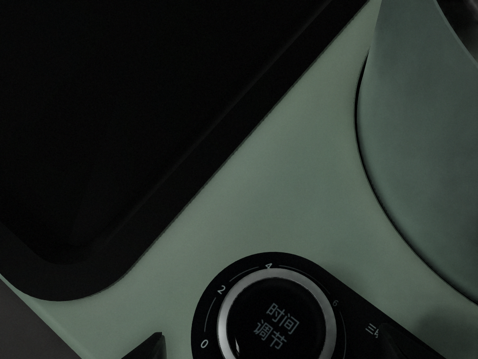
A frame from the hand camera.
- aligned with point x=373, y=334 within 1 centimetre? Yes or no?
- no
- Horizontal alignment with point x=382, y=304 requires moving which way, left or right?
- right
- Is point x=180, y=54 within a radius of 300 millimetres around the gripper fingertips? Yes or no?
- yes
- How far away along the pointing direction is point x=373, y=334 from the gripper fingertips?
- about 0.020 metres
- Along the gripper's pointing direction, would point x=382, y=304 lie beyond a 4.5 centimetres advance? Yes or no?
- no
